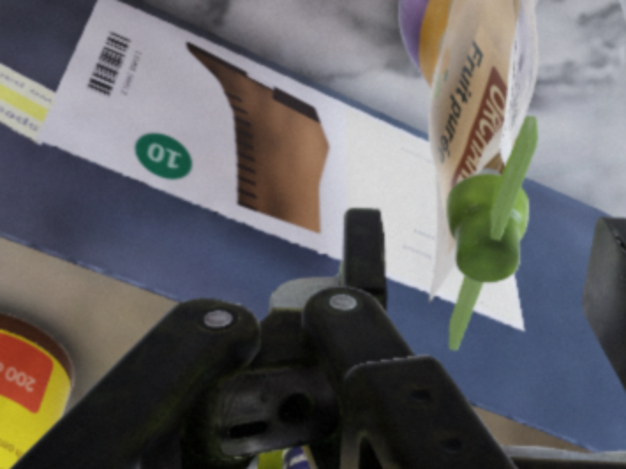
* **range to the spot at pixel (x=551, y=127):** 305 mm
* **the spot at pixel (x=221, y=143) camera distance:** 244 mm
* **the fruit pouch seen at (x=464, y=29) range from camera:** 206 mm
